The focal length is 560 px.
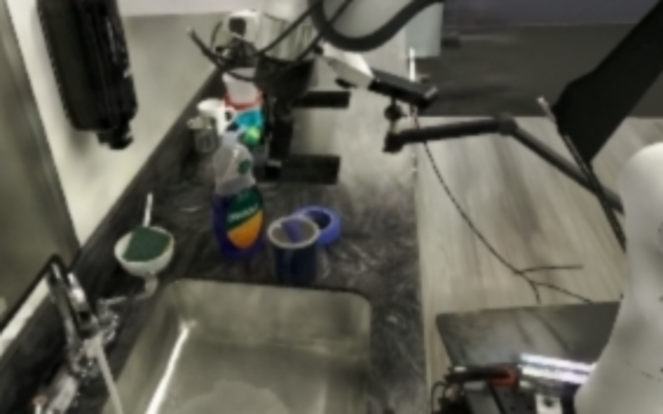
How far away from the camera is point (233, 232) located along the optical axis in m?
1.084

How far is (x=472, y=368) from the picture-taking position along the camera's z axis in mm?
960

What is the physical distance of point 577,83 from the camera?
761mm

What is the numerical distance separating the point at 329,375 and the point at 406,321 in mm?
198

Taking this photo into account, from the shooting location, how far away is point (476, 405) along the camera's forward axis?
37.63 inches

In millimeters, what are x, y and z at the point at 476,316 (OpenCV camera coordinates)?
(264, 204, 1121)

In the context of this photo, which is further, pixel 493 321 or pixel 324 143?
pixel 324 143

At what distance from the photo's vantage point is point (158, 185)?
4.294 ft

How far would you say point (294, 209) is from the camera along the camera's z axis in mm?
1279

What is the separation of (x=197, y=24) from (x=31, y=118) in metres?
1.180

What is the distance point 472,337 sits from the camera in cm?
107.6

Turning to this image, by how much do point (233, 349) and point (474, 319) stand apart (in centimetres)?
46.7

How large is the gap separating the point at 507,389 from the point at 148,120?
913mm

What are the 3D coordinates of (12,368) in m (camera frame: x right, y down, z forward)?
(-0.472, 0.241, 0.778)

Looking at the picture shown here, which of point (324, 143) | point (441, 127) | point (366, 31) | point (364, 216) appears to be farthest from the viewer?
point (324, 143)

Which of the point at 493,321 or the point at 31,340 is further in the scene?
the point at 493,321

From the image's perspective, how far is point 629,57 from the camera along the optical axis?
2.424 ft

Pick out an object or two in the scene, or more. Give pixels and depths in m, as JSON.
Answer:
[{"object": "white bowl", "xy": [158, 265], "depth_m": 1.053}, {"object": "soap bottle", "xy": [242, 239], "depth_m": 1.105}, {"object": "dark blue cup", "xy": [289, 232], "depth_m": 1.037}]
